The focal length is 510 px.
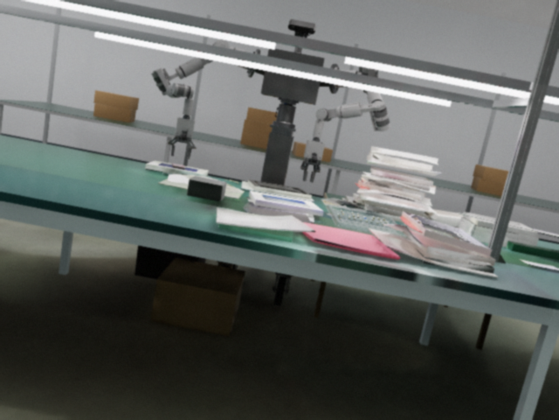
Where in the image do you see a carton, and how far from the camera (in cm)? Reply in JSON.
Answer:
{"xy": [216, 296], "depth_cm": 251.2}

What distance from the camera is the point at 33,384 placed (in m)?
1.859

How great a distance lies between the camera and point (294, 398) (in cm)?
210.4

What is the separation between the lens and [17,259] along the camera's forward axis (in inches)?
118.53

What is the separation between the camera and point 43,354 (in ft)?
6.770

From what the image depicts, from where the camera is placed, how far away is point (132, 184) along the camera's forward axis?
7.270 feet

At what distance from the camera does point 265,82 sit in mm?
2935

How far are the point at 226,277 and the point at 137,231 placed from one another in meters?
1.111

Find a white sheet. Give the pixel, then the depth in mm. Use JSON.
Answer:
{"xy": [238, 216], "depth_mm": 1832}

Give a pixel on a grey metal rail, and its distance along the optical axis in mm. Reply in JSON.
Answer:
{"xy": [520, 147], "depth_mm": 1961}

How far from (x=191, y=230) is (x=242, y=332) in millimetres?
1142

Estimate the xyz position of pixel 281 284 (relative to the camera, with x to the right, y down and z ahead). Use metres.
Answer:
(0.013, 0.433, 2.978)

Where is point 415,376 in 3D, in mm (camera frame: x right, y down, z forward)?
(664, 813, 2509)

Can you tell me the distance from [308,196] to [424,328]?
1031 millimetres

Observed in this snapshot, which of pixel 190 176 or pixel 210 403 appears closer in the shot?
pixel 210 403

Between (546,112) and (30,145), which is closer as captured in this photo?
(546,112)

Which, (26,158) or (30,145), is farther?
(30,145)

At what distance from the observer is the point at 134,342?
230.5cm

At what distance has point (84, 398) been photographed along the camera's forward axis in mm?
1835

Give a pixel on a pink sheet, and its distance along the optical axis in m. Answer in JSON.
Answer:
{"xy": [330, 238], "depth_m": 1.791}

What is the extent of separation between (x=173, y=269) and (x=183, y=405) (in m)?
0.905
